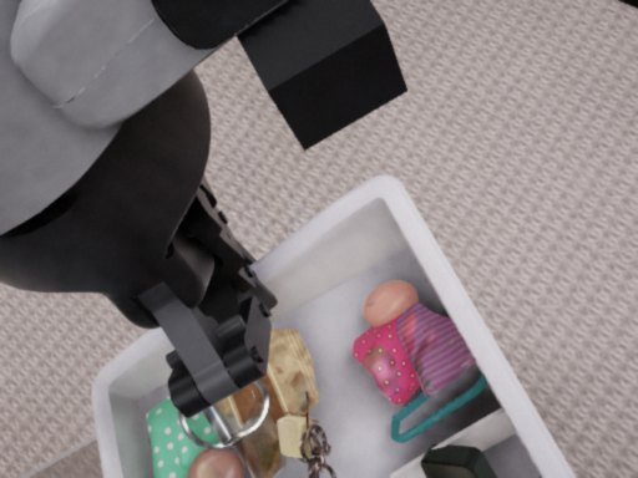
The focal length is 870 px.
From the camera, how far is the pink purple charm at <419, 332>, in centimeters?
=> I'd estimate 31.7 cm.
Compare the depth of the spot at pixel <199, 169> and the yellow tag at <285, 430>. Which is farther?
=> The yellow tag at <285, 430> is further away.
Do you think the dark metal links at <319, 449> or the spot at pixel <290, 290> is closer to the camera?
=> I'd say the dark metal links at <319, 449>.
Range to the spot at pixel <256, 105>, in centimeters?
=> It's about 62.5 cm away.
